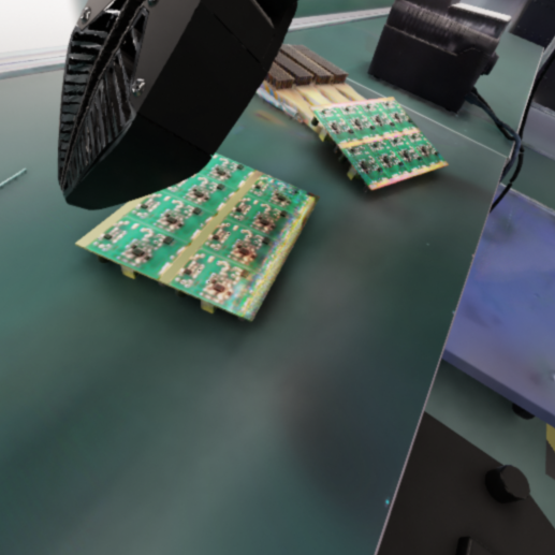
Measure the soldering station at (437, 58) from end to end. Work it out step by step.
Physical size: about 14.4 cm
Edge pixels: (380, 37), (479, 75)
Apparent size = sqrt((479 - 380)^2 + (75 - 37)^2) = 106 px
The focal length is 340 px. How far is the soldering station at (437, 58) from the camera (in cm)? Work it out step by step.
Distance from the camera = focal length * physical size / apparent size = 340 * 14.4 / 106 = 46.2 cm
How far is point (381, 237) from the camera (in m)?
0.259
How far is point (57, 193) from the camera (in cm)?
20.7
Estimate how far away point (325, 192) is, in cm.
28.0
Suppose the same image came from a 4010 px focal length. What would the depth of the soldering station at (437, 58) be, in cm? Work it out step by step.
Distance from the camera = focal length * physical size / apparent size = 4010 * 14.4 / 106 = 544.8 cm
